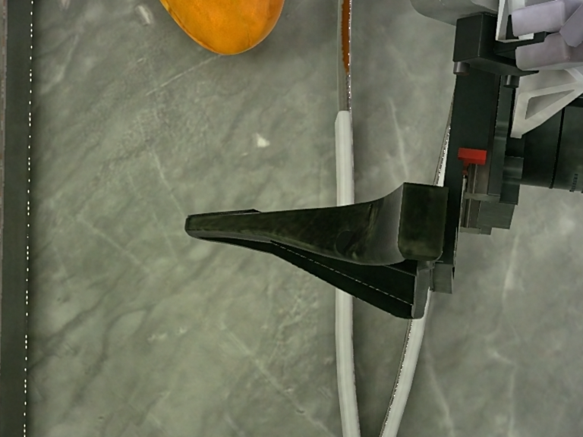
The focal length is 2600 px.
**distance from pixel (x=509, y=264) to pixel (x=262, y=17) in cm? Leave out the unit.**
13.5

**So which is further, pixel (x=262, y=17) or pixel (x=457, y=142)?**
pixel (x=262, y=17)

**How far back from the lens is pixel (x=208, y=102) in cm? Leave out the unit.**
100.2

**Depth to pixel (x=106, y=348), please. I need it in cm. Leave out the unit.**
98.3

